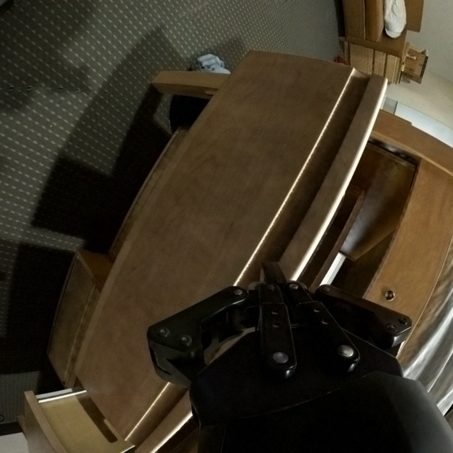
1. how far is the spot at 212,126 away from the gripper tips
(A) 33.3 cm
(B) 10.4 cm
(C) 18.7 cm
C
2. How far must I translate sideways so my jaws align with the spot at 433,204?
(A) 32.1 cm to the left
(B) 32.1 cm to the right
B
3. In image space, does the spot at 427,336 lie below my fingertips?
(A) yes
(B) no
A
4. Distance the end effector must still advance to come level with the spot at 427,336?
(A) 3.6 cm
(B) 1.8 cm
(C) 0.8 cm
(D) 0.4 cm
A
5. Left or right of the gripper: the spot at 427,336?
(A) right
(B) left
A
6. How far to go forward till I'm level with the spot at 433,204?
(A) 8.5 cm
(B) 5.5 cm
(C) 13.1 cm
C
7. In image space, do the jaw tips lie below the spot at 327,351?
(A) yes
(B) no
B
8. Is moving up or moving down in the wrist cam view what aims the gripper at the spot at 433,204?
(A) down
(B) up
B
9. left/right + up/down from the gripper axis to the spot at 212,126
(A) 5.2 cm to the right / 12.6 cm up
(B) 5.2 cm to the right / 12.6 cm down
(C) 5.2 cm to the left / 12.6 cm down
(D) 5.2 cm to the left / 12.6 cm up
D
